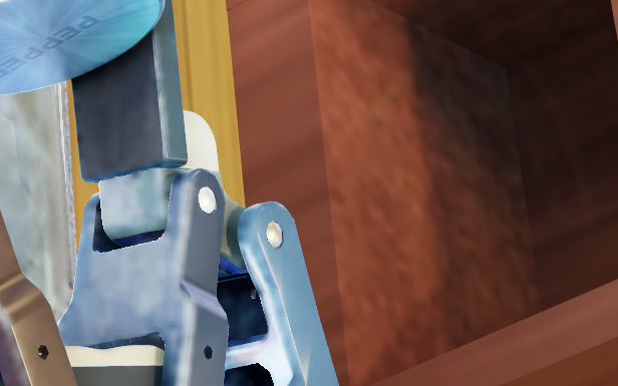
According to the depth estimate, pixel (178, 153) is 18.5 inches from the camera.
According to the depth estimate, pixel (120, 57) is 18.7 inches from the camera.
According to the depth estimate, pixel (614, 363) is 87.7 inches from the camera.
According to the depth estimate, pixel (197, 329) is 17.9 inches from the camera.
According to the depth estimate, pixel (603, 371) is 88.3 inches from the camera.
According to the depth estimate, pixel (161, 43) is 18.5 inches from the camera.
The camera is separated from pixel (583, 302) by 87.1 inches.
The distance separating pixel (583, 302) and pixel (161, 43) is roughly 69.5 inches.
